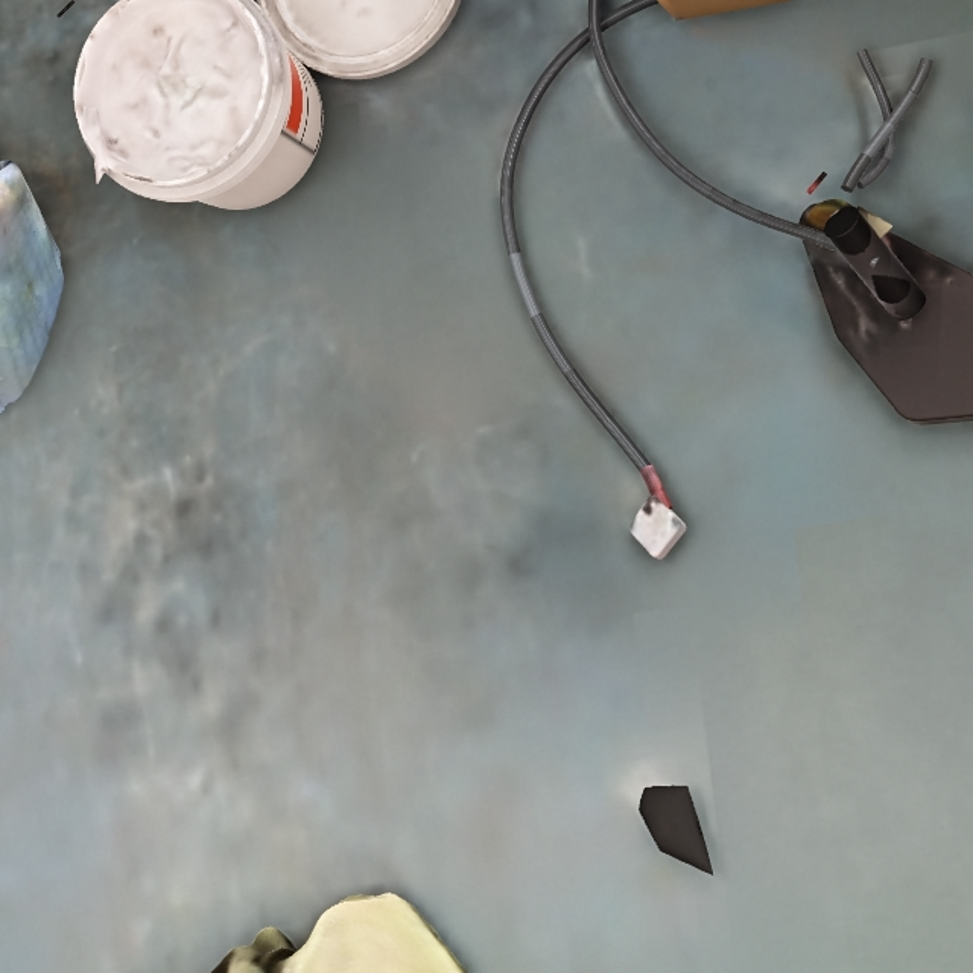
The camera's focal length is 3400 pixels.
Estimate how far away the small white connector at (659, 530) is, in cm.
180.4
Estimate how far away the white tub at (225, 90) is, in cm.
199.6
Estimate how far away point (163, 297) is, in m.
1.995
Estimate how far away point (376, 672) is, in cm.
192.0
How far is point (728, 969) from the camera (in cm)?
183.1
